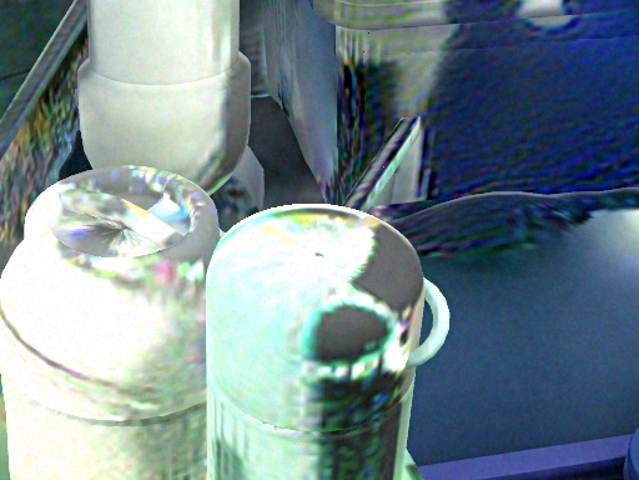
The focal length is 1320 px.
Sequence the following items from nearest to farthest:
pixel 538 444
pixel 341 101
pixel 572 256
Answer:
1. pixel 538 444
2. pixel 572 256
3. pixel 341 101

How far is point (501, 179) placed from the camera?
5.588 ft

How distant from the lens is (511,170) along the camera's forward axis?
1.697 metres

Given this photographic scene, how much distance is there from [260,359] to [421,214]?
1033 millimetres

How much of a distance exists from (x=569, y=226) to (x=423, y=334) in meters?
0.261

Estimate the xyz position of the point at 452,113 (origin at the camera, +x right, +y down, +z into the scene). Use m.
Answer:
(0.162, -0.155, 1.614)

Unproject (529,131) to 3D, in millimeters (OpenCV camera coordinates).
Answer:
(265, -136, 1663)

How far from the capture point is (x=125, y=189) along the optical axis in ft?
1.841

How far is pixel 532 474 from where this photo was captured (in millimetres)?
1219

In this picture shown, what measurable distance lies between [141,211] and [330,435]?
125 millimetres

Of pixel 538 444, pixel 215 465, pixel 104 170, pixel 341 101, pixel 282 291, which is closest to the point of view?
pixel 282 291

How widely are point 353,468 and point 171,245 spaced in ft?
0.372

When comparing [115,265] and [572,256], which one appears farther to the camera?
[572,256]

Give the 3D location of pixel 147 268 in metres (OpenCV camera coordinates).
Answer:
(-0.066, 0.011, 0.509)

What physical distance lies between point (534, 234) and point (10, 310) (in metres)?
0.940

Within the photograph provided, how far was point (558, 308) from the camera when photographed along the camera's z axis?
4.367 ft

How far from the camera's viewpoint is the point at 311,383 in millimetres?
452

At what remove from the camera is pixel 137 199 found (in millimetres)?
557

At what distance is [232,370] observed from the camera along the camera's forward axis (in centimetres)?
46.5

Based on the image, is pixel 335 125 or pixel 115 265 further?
pixel 335 125

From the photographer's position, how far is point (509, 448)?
1242 mm

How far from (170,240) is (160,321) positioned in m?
0.032

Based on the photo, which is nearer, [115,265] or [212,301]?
[212,301]
